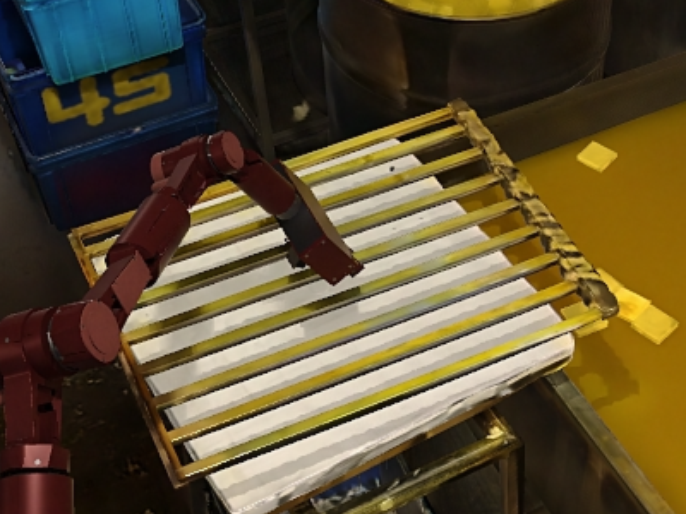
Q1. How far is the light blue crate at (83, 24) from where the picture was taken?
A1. 9.5ft

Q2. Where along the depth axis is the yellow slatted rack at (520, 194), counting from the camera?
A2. 6.1ft

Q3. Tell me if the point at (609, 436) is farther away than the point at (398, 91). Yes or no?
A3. no

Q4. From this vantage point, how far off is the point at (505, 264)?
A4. 6.2ft

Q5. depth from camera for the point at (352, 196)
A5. 6.2ft

